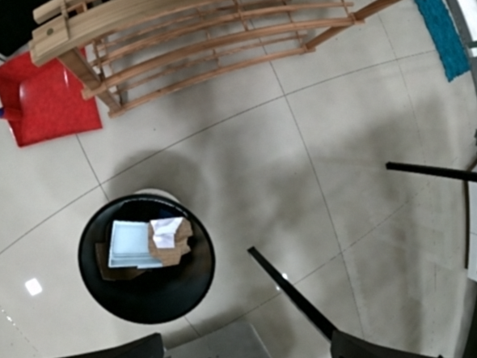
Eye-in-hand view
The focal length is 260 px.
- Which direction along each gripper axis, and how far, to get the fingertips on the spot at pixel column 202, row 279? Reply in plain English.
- In the end effector's own frame, reaching the spot at pixel column 202, row 279 takes a move of 10.2 cm to the left, 13.2 cm down and 38.5 cm forward.
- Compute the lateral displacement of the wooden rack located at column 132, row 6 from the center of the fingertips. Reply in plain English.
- Compared with the fingertips, the wooden rack located at column 132, row 6 sits off to the side by 11.5 cm to the left.
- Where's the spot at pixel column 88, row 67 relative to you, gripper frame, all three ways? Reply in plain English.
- The three-part move needed to put the fingertips on the spot at pixel column 88, row 67 is 21.9 cm to the left, 23.5 cm up and 18.1 cm forward.
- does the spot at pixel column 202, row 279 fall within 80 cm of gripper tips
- yes
